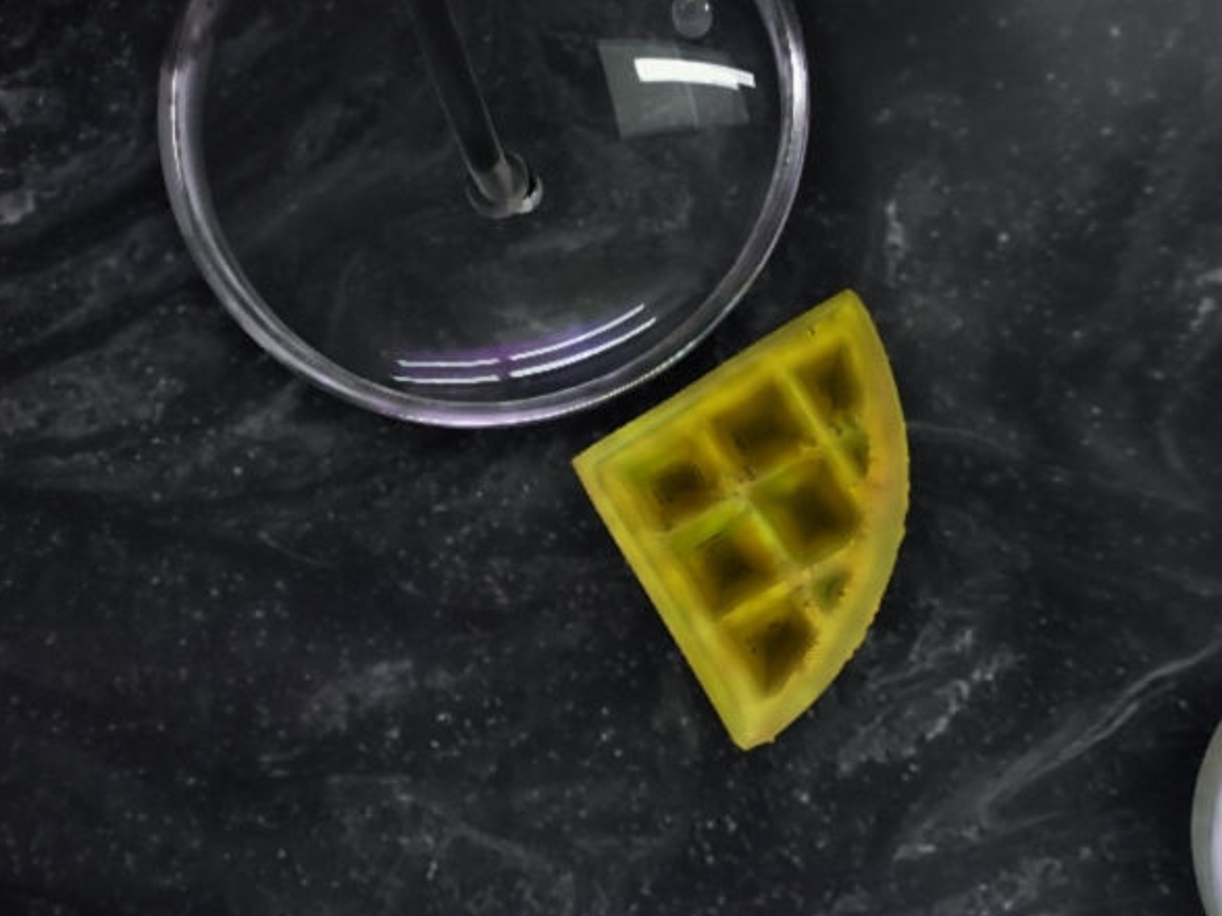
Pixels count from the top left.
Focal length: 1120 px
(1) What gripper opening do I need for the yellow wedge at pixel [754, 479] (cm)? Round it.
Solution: About 7 centimetres across.
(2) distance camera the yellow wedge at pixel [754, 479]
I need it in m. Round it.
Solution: Somewhere near 0.26 metres.
